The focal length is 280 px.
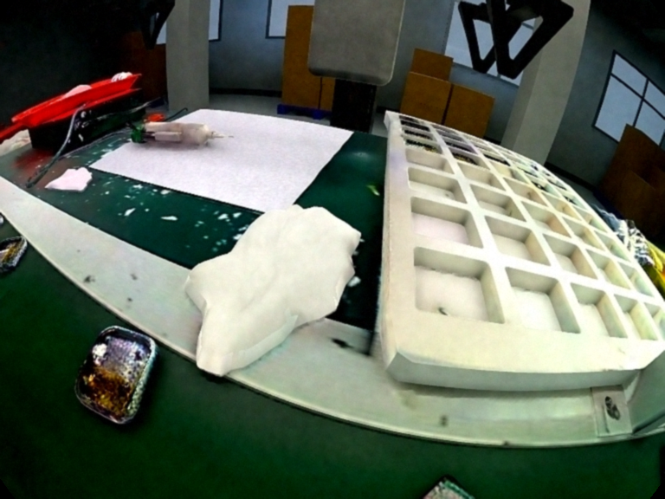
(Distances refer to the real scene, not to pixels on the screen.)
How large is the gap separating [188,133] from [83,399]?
0.30 metres

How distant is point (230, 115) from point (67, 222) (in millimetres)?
329

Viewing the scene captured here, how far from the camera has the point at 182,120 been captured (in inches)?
15.36

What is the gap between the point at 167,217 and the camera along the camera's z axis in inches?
7.47

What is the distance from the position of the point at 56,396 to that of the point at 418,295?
20.8cm

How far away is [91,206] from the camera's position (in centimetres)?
19.0

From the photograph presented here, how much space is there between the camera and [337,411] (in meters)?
0.10

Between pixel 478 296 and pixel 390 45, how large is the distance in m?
0.48

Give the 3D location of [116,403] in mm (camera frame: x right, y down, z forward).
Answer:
(-94, 67, 82)

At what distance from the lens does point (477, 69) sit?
21.6 centimetres

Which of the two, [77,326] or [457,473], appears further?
[77,326]

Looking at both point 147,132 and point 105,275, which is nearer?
point 105,275

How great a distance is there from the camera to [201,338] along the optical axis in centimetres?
11.2

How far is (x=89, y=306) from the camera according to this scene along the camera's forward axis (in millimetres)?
123

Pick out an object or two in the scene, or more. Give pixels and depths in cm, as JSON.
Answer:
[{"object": "thin hose", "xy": [91, 100], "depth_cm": 31.1}, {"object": "white compartment tray", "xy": [475, 281], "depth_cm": 16.2}, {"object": "white sheet", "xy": [265, 150], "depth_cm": 29.9}, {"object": "crumpled white tissue", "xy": [305, 284], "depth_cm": 14.3}, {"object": "red plastic tray", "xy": [61, 106], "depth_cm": 27.1}]

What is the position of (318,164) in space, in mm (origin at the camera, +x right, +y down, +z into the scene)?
(-15, -89, 282)

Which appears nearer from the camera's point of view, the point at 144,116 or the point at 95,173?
the point at 95,173

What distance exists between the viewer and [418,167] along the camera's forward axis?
0.25 meters
